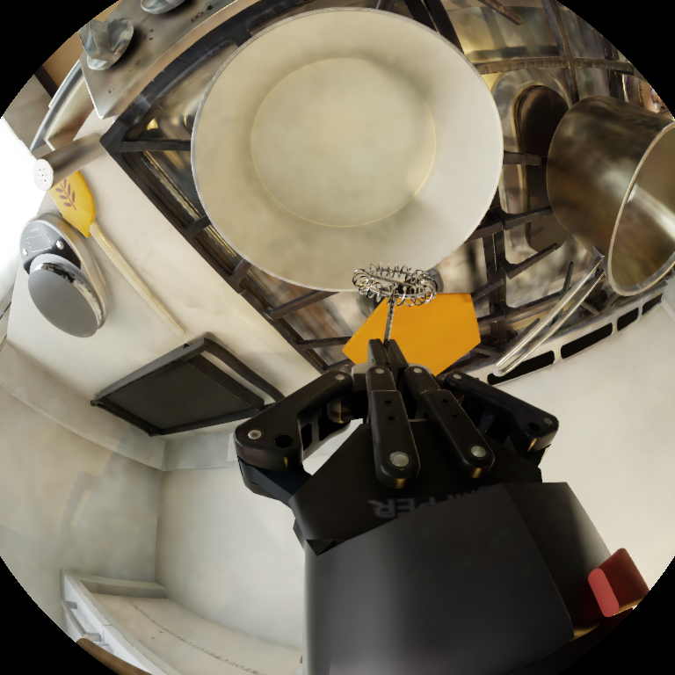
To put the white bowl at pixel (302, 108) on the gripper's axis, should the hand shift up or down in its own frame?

up

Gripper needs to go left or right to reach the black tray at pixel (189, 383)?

left

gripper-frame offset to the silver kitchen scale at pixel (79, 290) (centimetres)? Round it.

35 left / 4 up / 10 forward

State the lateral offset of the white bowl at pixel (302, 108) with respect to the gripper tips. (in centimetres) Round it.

5 left

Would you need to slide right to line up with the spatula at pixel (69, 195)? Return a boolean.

false

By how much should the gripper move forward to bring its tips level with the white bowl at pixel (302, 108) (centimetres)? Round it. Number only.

4

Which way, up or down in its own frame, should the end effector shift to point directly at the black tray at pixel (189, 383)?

down

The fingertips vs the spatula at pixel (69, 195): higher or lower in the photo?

lower

